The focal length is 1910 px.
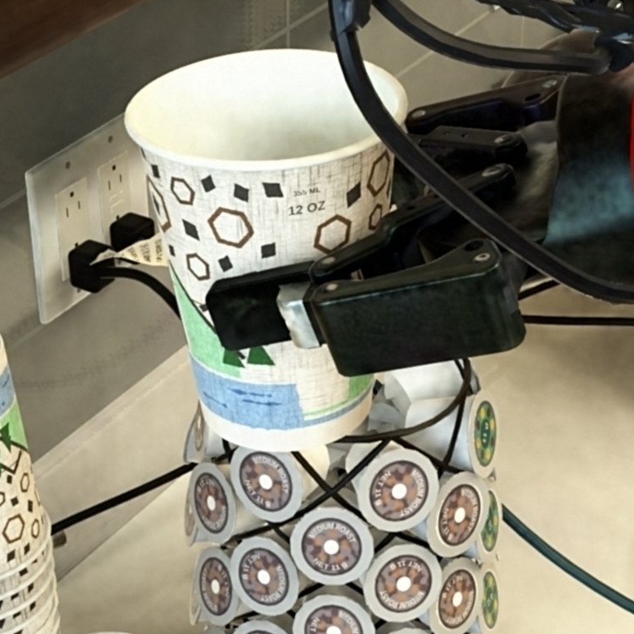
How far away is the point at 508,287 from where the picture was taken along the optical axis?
1.791ft

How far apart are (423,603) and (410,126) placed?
50.8 cm

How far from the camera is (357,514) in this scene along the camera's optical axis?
108.4cm

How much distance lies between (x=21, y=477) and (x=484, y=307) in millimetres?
446

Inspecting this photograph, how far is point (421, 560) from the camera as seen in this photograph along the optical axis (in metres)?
1.105

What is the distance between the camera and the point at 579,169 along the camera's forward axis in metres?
0.558

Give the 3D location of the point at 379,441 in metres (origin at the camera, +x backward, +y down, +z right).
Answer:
(-1.097, 0.072, 0.036)

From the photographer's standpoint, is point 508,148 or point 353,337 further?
point 508,148

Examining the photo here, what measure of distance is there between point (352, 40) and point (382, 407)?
78.0 cm

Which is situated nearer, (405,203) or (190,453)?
(405,203)

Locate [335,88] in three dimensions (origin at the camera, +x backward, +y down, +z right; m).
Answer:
(-0.643, -0.077, 0.006)

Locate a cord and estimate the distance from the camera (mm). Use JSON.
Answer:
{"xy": [631, 608], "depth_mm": 1236}

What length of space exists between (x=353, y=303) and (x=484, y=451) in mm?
578

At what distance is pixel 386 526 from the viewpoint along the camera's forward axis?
1080 mm

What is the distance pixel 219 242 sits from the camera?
0.595 meters

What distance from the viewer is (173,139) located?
0.637m

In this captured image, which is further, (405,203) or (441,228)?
(405,203)

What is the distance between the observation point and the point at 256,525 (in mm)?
1126
